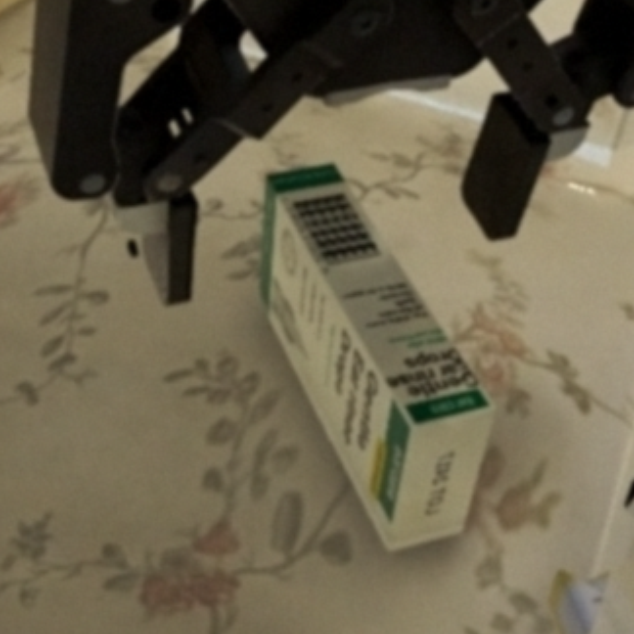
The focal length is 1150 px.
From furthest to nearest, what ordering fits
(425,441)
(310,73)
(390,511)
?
(390,511)
(425,441)
(310,73)

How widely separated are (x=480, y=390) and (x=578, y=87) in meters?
0.08

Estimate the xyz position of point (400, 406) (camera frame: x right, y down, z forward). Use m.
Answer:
(0.019, 0.021, 0.273)

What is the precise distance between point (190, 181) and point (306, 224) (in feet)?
0.23

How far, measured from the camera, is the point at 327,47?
9.03 inches

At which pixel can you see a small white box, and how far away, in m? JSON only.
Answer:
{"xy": [339, 290], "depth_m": 0.301}

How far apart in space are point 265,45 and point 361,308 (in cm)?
8.5

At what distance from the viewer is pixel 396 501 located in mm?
288

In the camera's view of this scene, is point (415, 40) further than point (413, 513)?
No

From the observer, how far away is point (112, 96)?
22.3cm

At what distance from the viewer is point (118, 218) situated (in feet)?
0.84

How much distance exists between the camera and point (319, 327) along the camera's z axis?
316 millimetres

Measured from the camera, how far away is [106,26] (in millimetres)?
210

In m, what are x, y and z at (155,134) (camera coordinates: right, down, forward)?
(-0.036, -0.040, 0.251)

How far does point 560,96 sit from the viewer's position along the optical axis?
278mm

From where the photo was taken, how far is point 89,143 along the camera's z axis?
0.756 feet

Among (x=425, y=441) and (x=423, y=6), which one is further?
(x=425, y=441)

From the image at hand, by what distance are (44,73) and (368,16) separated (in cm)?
6.6
